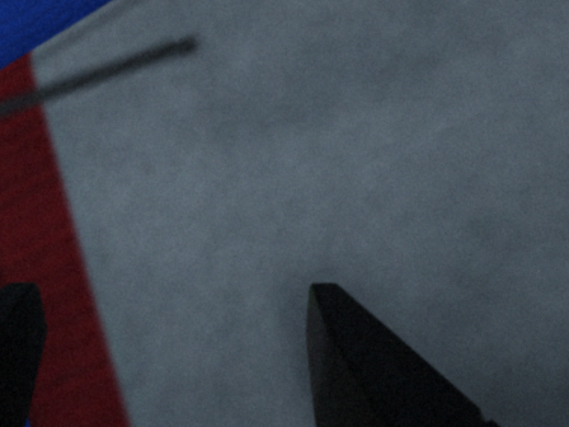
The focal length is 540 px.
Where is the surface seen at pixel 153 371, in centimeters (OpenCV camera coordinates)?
(-3.5, 4.2, 13.8)

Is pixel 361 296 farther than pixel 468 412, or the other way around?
pixel 361 296

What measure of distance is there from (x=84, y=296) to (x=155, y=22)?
82 mm

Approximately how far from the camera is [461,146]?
0.13 metres

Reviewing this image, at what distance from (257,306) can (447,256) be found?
0.151 feet

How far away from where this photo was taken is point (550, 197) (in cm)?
12.1

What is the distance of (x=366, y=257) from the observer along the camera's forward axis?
129 millimetres

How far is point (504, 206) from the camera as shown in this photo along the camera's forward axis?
4.86 inches

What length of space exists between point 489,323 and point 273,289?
0.159 feet

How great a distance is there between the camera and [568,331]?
0.383 ft

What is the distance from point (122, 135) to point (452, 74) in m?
0.09

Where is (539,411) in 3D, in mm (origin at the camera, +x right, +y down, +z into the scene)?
(52, 40, 116)

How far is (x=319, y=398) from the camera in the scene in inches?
2.97

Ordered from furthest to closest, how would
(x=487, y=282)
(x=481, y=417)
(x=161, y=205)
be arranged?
1. (x=161, y=205)
2. (x=487, y=282)
3. (x=481, y=417)

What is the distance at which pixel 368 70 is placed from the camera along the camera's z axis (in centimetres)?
13.6

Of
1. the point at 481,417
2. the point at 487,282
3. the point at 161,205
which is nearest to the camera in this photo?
the point at 481,417

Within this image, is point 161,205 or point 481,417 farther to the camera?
point 161,205

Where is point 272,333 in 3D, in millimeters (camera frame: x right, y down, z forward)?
(-3, 29, 132)

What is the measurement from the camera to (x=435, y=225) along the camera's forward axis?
126 mm

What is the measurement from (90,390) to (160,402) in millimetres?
22

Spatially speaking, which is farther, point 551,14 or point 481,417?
point 551,14

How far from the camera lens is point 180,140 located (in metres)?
0.15
